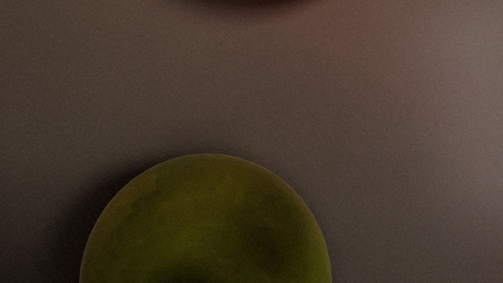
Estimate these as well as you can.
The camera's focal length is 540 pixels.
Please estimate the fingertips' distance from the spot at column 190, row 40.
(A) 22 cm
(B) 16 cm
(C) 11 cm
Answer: C
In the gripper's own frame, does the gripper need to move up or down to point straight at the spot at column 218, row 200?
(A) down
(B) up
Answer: A
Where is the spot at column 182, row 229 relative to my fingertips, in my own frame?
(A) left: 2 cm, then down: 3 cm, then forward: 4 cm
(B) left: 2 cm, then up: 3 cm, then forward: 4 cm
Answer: A
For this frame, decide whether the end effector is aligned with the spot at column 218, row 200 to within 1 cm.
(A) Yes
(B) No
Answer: B
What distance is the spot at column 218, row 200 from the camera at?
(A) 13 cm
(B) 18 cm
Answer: A
